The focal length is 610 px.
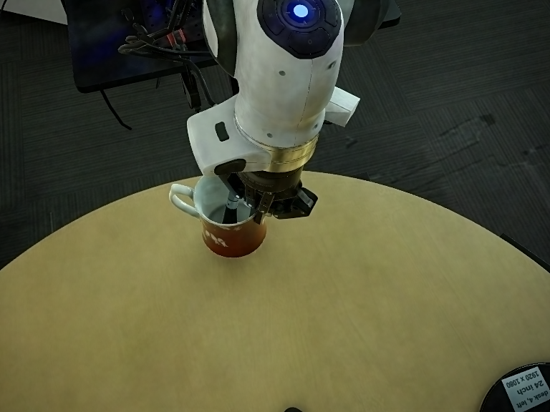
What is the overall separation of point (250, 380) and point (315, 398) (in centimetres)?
8.7

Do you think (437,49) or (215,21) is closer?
(215,21)

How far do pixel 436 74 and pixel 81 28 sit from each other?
125.9 cm

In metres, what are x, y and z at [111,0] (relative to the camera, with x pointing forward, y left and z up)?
(1.177, 0.313, 0.394)

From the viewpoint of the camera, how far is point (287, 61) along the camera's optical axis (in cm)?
48.1

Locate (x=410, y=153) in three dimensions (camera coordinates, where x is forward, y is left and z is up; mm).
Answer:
(1863, -411, 159)

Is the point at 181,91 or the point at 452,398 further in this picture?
the point at 181,91

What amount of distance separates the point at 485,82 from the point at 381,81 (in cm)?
33.4

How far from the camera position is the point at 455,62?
80.64 inches

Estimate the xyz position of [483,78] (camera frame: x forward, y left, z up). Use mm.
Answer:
(2007, -681, 417)

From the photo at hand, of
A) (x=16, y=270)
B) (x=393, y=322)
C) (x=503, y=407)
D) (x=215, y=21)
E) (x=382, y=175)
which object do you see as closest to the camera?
(x=215, y=21)

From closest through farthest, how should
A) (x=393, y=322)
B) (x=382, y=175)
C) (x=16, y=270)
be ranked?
(x=393, y=322) → (x=16, y=270) → (x=382, y=175)

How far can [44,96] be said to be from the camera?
6.712 feet

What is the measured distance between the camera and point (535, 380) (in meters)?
0.772

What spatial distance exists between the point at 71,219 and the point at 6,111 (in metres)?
0.507

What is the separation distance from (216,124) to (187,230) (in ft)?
1.143

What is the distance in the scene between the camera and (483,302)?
843 millimetres

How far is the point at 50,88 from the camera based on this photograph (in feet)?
6.774

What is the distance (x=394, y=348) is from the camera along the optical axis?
81.3cm

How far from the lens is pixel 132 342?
83.1cm

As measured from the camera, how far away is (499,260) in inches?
34.42

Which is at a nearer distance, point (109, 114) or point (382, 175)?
point (382, 175)

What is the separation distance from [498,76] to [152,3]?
1288 millimetres
